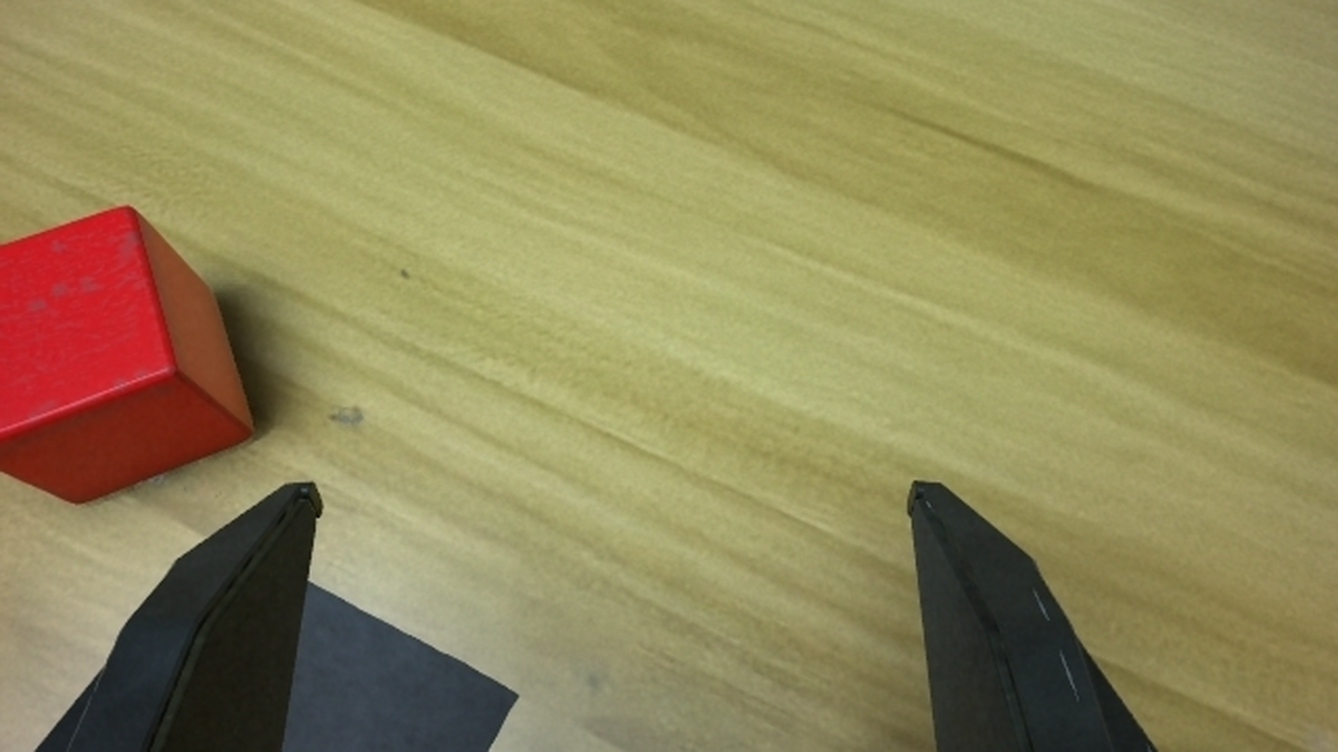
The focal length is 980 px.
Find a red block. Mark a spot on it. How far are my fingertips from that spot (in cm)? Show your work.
Where the fingertips would meet: pixel (614, 491), depth ≈ 12.7 cm
Red block: pixel (155, 362), depth ≈ 18.0 cm
Ahead = object depth - fingertip depth = 18.0 - 12.7 = 5.3 cm
Right of the fingertips ≈ -8.7 cm
Down from the fingertips ≈ -1.8 cm
Distance = √(ahead² + right² + down²) = √(5.3² + (-8.7)² + (-1.8)²) = 10.3 cm
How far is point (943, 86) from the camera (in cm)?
25.5
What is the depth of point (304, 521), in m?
0.122
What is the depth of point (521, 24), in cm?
26.1
